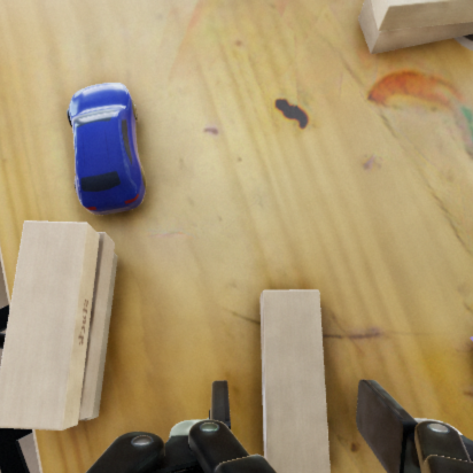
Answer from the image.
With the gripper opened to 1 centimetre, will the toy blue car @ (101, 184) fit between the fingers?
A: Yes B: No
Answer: B
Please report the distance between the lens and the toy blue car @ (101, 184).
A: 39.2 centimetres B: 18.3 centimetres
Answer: B
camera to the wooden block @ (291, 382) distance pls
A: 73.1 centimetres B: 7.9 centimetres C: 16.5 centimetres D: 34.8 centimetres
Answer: C
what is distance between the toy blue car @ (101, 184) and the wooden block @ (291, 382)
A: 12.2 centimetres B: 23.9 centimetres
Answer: A
